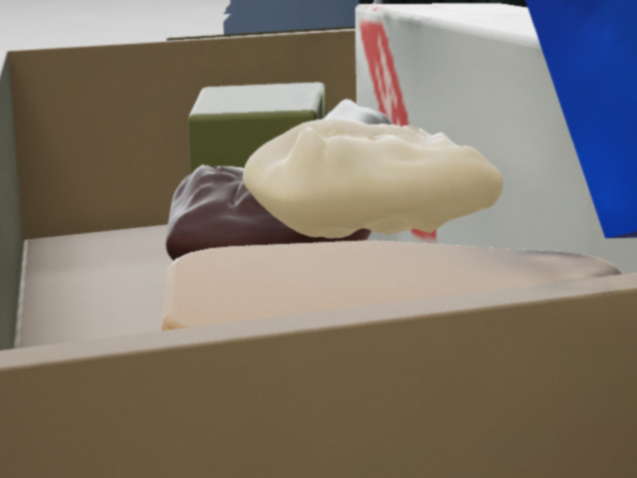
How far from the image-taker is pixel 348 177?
1.024ft

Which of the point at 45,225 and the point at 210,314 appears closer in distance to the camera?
the point at 210,314

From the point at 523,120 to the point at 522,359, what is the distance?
14.8 centimetres

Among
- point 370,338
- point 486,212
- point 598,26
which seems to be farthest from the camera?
point 486,212

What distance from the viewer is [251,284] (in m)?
0.27

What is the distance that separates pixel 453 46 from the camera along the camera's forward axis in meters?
0.36

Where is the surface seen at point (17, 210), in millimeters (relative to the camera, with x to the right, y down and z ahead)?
(-106, -10, 478)

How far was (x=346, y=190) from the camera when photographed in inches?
12.25

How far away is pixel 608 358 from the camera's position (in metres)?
0.19

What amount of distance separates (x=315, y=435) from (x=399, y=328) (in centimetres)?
1.8

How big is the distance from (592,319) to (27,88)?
343mm

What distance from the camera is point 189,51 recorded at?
51.2cm

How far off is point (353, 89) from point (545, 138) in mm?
226

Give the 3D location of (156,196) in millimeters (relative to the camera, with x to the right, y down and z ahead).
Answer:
(-62, -16, 521)

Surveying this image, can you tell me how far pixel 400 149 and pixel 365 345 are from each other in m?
0.14

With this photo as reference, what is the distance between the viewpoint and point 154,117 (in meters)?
0.51

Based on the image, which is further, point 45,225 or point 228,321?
point 45,225

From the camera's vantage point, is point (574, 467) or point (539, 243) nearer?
point (574, 467)

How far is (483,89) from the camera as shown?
0.35 m

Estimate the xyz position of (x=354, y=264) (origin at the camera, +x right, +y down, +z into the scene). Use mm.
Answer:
(8, 5, 281)

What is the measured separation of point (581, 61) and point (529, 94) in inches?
3.25

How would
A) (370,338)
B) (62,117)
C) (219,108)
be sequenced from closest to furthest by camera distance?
(370,338) → (219,108) → (62,117)

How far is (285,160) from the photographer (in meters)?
0.32
